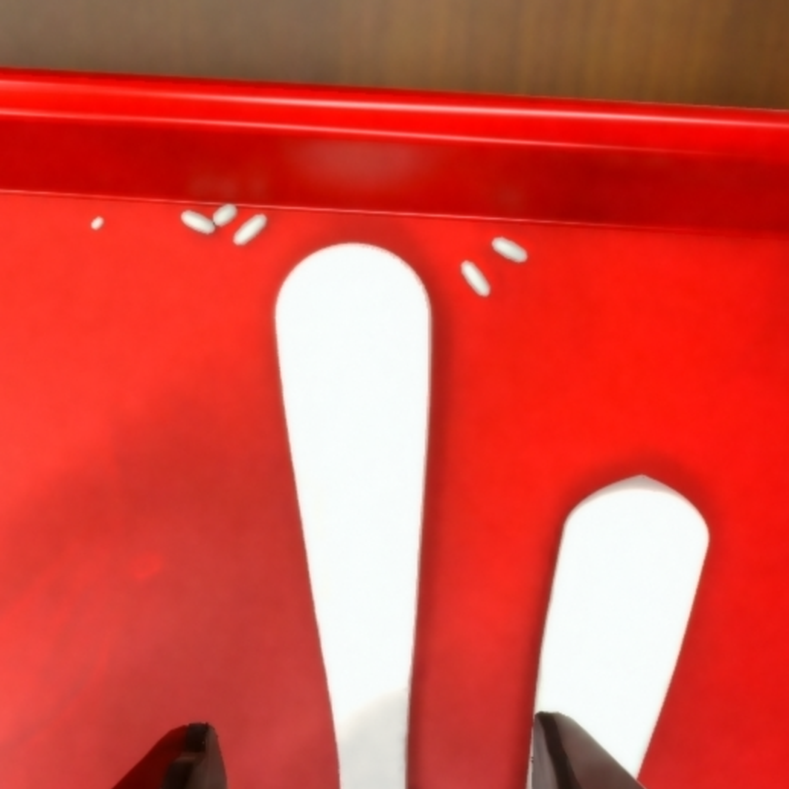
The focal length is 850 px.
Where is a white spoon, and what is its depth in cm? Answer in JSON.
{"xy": [588, 675], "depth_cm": 13.4}
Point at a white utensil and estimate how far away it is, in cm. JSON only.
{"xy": [378, 479], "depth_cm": 12.7}
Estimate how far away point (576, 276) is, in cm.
12.0
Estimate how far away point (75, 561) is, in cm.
14.0
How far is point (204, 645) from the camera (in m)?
0.145
